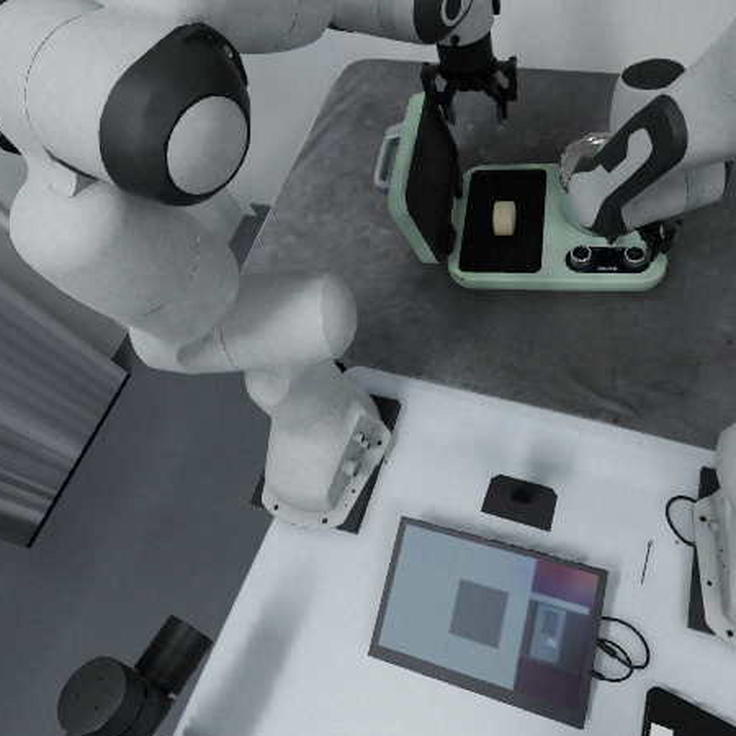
Input: Checking: how far is the surface at (587,179) from my camera right now?
Output: 65.3 cm.
Input: Check: the surface at (323,573) nearer than 180 cm to camera?
Output: Yes.
Input: Is the surface at (499,426) in front of the surface at (84,234), as seen from the camera?
Output: No.
Input: Seen from the camera, which is farther off, the surface at (255,61) or the surface at (177,622)?
Output: The surface at (255,61).
Input: Give me the range from the camera to the surface at (198,134).
Output: 39.9 cm.
Input: Estimate the real-world distance between the surface at (198,134) and the surface at (177,622).
Output: 55.1 cm.
Input: What's the straight distance from the surface at (84,234) over to the surface at (323,573)?
Output: 63.2 cm.
